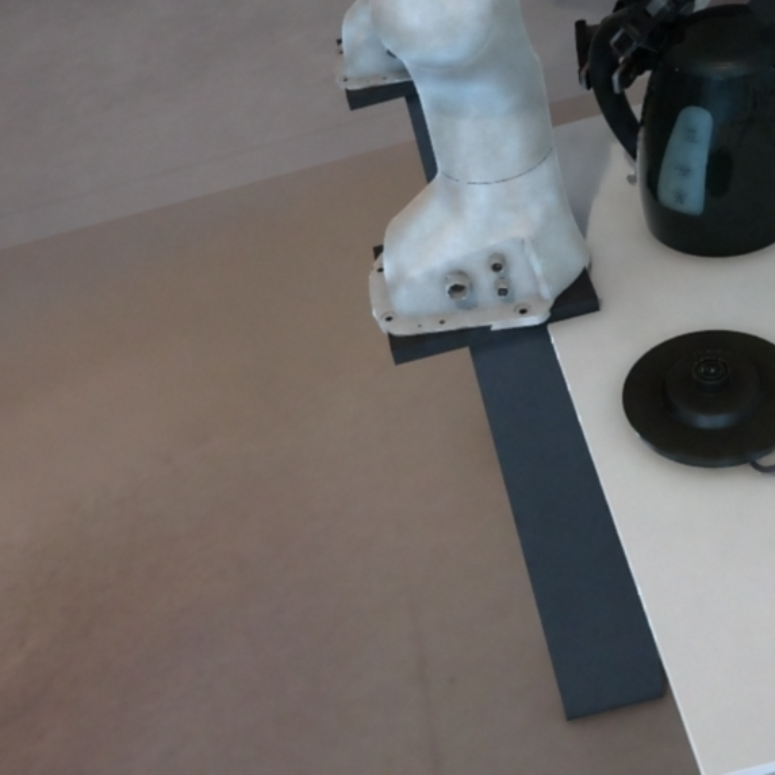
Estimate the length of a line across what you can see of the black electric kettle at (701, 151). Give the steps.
Real span ~ 23.1 cm
Edge pixels: (700, 256), (703, 8)
Span in pixels = sqrt((703 - 700)**2 + (256 - 8)**2) = 248 px
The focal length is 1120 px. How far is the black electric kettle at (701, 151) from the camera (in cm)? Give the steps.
Distance = focal length * real span / span in pixels = 1120 * 23.1 / 248 = 104.3 cm
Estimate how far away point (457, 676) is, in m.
1.672
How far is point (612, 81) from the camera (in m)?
1.101
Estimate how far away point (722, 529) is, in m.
0.860
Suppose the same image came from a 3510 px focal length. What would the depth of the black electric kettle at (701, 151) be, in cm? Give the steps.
Distance = focal length * real span / span in pixels = 3510 * 23.1 / 248 = 326.9 cm
